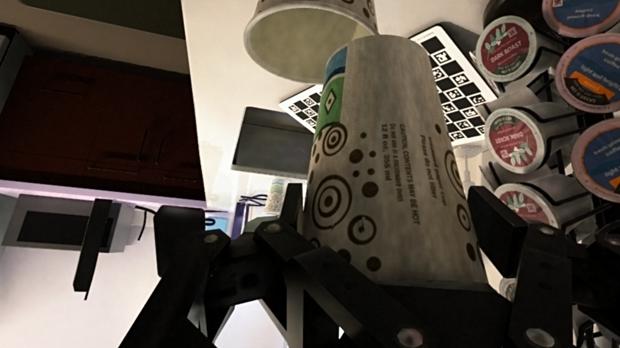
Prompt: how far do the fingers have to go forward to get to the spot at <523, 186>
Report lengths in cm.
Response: Around 5.7 cm to go.

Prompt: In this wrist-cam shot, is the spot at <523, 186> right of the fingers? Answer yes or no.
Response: yes

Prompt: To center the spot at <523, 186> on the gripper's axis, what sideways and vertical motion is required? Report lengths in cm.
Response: Shift 10.6 cm right and 2.1 cm down.

